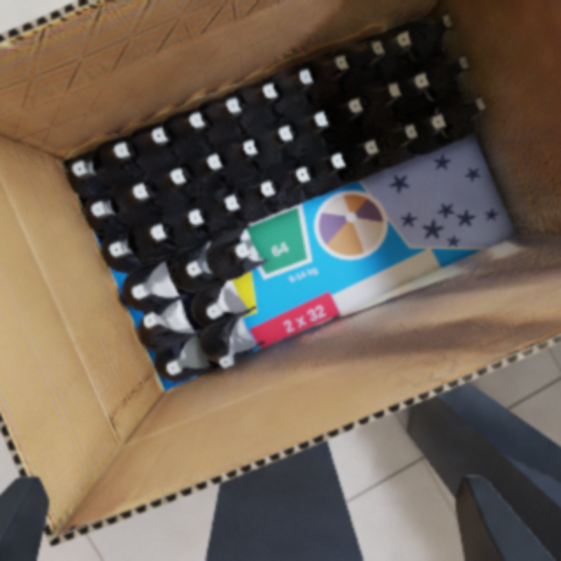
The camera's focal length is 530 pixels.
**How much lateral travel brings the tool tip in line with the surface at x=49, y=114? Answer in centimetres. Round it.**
19 cm to the left

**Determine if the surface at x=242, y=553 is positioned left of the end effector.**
yes

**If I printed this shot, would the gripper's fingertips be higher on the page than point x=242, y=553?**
yes

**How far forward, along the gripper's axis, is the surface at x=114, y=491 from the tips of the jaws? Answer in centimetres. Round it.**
13 cm

